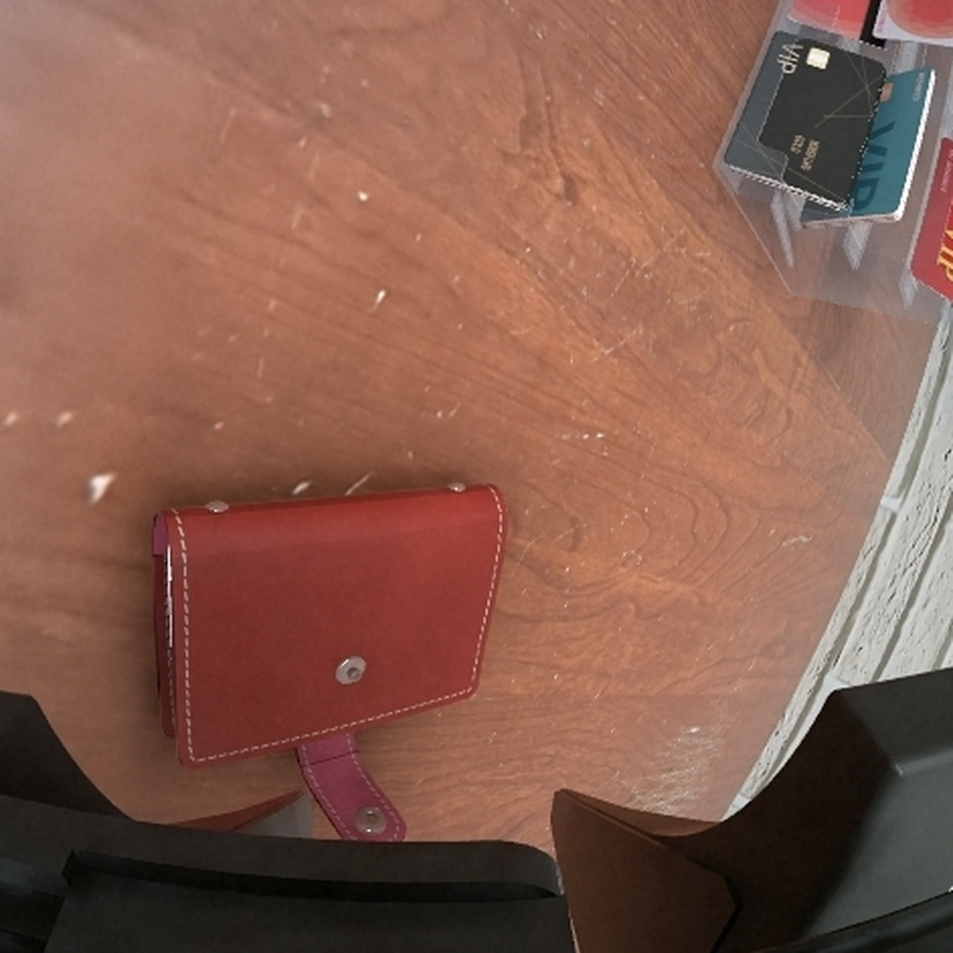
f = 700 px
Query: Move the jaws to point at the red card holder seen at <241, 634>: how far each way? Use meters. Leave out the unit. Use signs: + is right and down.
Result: (-0.048, -0.024)
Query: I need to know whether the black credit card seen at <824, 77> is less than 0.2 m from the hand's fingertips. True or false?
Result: False.
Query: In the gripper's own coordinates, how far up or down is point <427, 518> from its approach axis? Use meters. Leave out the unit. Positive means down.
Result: -0.039
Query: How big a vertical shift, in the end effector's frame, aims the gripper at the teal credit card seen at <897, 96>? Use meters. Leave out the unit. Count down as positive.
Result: -0.187
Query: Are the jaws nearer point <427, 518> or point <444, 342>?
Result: point <427, 518>
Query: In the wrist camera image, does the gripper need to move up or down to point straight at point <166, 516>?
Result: up
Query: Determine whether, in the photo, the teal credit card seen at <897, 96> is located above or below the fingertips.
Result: Above.
